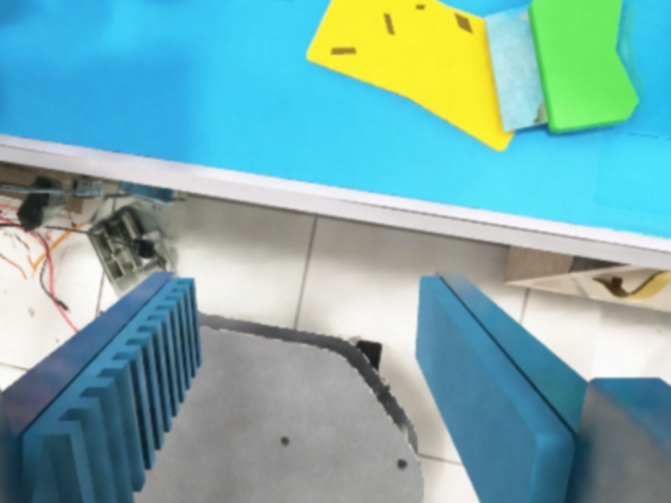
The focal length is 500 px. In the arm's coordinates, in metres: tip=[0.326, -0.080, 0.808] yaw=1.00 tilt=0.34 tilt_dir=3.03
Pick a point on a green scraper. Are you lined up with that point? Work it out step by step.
Green scraper: at (580, 85)
Where the gripper would land: (383, 289)
Error right in the picture: about 0.073 m
Error up in the picture: about 0.068 m
Picture right, in the arm's axes = (cos(yaw), sin(yaw)) = (cos(1.00), sin(1.00)) = (0.540, 0.841)
Picture up, in the arm's axes = (-sin(yaw), cos(yaw)) = (-0.841, 0.540)
Move = error right * picture right + error up * picture up = 0.073 * (0.540, 0.841) + 0.068 * (-0.841, 0.540) = (-0.018, 0.098) m
New position = tip + move = (0.326, -0.080) + (-0.018, 0.098) = (0.308, 0.018) m
Distance to move = sqrt((-0.018)^2 + 0.098^2) = 0.100 m
Lined up (within 0.02 m)? 0.100 >= 0.02, so no
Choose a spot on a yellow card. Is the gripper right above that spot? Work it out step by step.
Yellow card: at (357, 39)
Where the gripper would land: (383, 289)
Error right in the picture: about 0.003 m
Error up in the picture: about 0.088 m
Picture right, in the arm's axes = (cos(yaw), sin(yaw)) = (cos(1.00), sin(1.00)) = (0.540, 0.841)
Picture up, in the arm's axes = (-sin(yaw), cos(yaw)) = (-0.841, 0.540)
Move = error right * picture right + error up * picture up = 0.003 * (0.540, 0.841) + 0.088 * (-0.841, 0.540) = (-0.072, 0.050) m
New position = tip + move = (0.326, -0.080) + (-0.072, 0.050) = (0.254, -0.030) m
Distance to move = sqrt((-0.072)^2 + 0.050^2) = 0.088 m
Lined up (within 0.02 m)? 0.088 >= 0.02, so no
